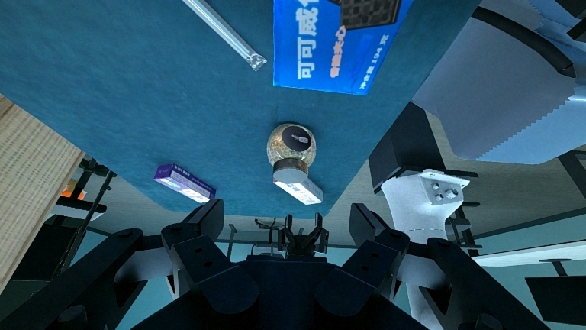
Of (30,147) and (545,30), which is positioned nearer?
(545,30)

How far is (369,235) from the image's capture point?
0.11m

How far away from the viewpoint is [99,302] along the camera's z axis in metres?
0.07

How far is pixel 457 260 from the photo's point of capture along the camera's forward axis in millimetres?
83

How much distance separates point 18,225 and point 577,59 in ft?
5.97

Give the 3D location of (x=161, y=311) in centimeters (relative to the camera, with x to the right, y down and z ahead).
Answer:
(-3.6, 4.0, 5.8)

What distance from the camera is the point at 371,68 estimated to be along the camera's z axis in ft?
0.63

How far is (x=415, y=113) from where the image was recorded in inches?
26.33

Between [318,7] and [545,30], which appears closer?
[318,7]

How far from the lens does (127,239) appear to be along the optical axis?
3.45 inches

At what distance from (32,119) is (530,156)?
169.4 centimetres

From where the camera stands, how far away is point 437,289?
93mm

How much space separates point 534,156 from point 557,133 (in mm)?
84

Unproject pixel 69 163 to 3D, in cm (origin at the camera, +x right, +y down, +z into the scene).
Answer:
(-121.9, -0.6, 117.2)

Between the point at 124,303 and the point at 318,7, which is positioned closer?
the point at 124,303

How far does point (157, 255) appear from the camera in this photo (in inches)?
3.60

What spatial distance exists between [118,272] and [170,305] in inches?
1.83
